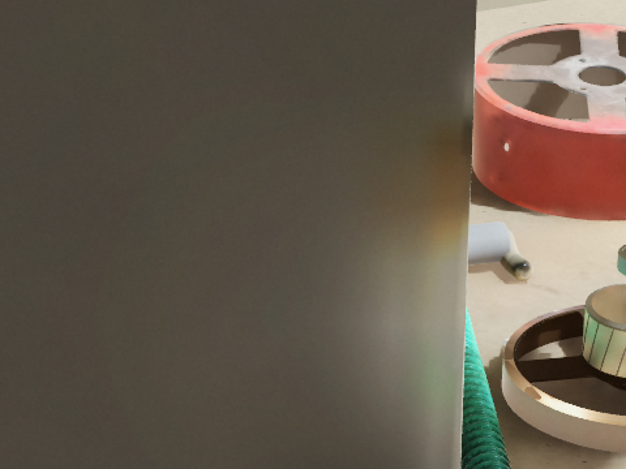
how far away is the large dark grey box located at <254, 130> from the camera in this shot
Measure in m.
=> 2.42 m
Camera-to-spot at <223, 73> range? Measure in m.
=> 2.40 m
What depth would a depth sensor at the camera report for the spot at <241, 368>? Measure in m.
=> 2.47 m
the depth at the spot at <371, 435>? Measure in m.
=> 2.49 m
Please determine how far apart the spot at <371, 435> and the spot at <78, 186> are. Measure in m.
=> 0.19 m
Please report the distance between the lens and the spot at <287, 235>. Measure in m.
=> 2.44 m
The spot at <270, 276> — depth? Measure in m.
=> 2.45 m
